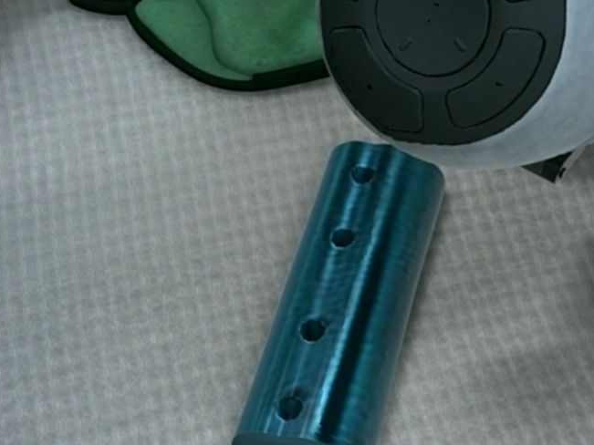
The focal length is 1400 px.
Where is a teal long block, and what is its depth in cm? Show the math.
Position in the image: (325, 360)
Edge pixels: (282, 288), (406, 324)
Size in pixels = √((406 - 282)² + (324 - 288)²) = 129 px
Physical size ≈ 5.9 cm
Distance from the camera = focal length × physical size / size in pixels = 1400 × 5.9 / 129 = 64.0 cm
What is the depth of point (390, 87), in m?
0.365
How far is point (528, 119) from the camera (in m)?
0.358
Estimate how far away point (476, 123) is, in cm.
36.0
